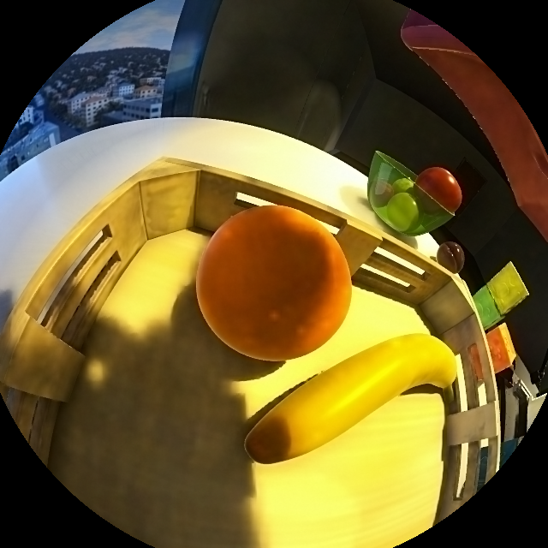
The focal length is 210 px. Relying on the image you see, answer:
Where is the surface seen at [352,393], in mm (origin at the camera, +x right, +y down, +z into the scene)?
(33, 51, 73)

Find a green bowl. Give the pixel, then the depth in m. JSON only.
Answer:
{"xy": [409, 215], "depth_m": 0.216}

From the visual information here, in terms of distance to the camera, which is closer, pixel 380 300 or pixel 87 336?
pixel 87 336

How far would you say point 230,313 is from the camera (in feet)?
0.21

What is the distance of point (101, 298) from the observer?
8.9 cm

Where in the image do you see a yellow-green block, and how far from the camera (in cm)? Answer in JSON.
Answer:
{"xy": [500, 284], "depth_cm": 16.0}

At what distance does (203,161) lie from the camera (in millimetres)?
227

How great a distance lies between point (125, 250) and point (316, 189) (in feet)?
0.79

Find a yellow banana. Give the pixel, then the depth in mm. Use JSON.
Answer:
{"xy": [287, 431], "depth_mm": 63}

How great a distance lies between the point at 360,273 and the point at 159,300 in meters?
0.15

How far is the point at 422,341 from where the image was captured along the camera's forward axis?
0.311 ft

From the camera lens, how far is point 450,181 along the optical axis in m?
0.18

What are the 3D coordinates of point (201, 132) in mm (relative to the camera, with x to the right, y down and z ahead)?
(-135, -264, 304)

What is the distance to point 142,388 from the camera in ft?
0.25

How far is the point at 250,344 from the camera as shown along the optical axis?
0.07 metres

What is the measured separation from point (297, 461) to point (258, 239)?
4.29 inches

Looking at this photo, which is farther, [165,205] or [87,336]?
[165,205]

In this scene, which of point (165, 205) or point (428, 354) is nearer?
point (428, 354)

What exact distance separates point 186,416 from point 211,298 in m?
0.06

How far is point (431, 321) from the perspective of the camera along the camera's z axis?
0.545ft

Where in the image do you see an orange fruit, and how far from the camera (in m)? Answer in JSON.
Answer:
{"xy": [273, 305], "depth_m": 0.062}
